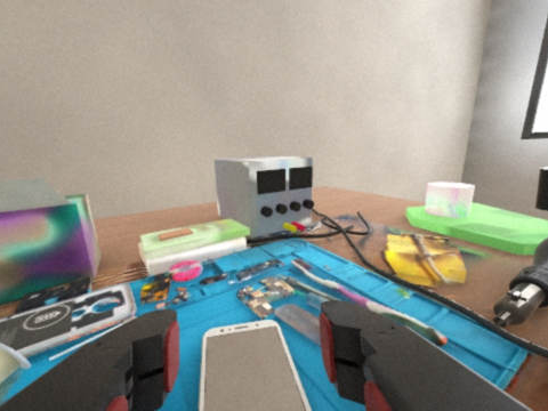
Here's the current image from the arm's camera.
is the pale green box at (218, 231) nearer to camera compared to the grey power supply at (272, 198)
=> Yep
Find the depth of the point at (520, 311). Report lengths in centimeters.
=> 23.7 centimeters
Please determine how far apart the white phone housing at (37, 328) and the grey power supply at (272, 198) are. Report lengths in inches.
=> 14.7 inches
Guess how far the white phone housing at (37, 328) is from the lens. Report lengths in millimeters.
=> 209 millimeters
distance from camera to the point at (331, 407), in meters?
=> 0.163 meters
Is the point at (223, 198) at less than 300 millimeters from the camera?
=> Nope
